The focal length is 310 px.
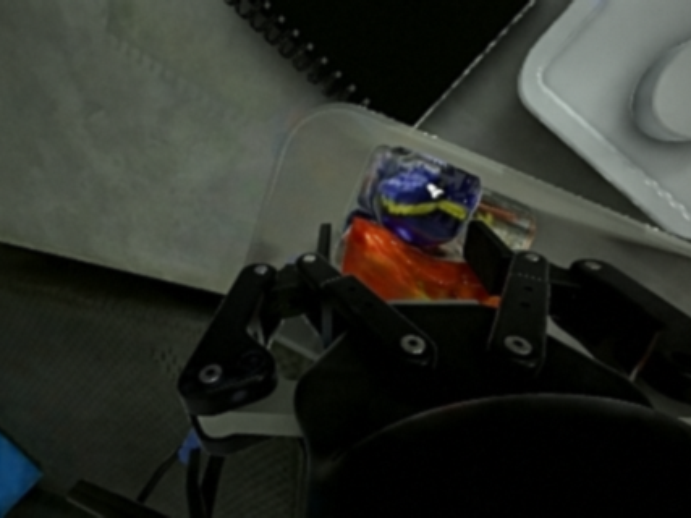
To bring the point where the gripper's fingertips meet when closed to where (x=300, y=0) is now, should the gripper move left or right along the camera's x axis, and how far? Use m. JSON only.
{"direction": "left", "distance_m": 0.059}

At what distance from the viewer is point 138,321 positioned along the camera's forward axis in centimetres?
46.1

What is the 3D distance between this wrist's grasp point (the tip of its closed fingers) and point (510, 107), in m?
0.14

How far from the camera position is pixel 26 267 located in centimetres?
55.2

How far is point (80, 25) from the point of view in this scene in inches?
10.76

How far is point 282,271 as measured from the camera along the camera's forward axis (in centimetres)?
12.5

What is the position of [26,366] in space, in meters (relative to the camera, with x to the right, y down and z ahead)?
(-0.602, 0.203, 0.555)

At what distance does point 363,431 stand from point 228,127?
28.1 cm

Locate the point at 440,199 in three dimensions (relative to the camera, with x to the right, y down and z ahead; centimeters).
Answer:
(4.4, -2.7, 14.6)

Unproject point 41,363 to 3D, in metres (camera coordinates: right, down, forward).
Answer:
(-0.561, 0.192, 0.544)

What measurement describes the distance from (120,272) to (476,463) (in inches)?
26.81

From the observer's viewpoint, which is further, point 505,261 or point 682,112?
point 682,112

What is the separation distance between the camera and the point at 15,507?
2.050ft

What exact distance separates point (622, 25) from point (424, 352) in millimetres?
220

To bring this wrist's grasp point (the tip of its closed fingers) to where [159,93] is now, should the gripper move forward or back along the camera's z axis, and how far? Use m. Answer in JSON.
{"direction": "forward", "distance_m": 0.104}

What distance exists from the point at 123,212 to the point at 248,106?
0.623 ft

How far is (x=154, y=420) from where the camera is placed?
1.731ft

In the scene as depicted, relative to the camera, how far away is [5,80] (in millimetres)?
309

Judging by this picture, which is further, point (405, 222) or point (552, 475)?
point (405, 222)

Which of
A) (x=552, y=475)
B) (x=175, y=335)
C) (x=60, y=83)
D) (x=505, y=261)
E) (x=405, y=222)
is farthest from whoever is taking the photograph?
(x=175, y=335)

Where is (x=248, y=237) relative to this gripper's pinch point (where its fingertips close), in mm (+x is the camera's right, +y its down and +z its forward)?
(-124, -7, 130)

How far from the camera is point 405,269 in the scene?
17.0cm

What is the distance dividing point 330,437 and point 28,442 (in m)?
0.91

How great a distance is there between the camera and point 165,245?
12.96 inches

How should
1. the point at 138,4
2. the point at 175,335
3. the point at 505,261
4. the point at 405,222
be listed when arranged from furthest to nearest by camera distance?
1. the point at 175,335
2. the point at 138,4
3. the point at 405,222
4. the point at 505,261

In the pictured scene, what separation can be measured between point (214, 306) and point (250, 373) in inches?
17.44

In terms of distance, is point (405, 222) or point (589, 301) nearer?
point (589, 301)
